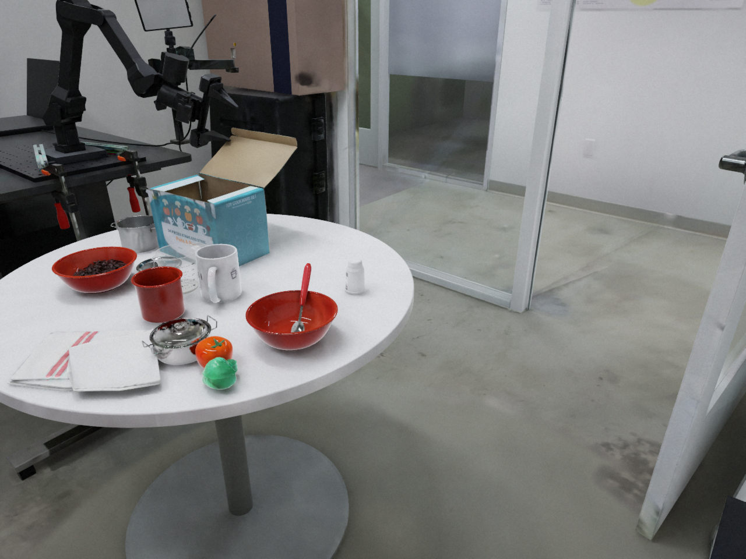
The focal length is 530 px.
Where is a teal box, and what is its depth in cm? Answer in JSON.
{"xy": [223, 176], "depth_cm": 132.5}
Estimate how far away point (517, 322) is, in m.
2.46
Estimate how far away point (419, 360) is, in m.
2.18
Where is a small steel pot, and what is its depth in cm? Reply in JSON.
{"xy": [189, 352], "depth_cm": 87.8}
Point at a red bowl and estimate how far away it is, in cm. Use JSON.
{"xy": [111, 283], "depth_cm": 109.8}
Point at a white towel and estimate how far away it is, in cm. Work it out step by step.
Pixel: (91, 368)
Edges: (22, 362), (157, 358)
Span in the image = sqrt((157 - 22)^2 + (362 - 358)^2) = 135 px
Actual span: about 21.8 cm
Distance from the camera = focal length * actual span / span in the image = 530 * 21.8 / 135 = 85.6 cm
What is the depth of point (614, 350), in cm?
225.2
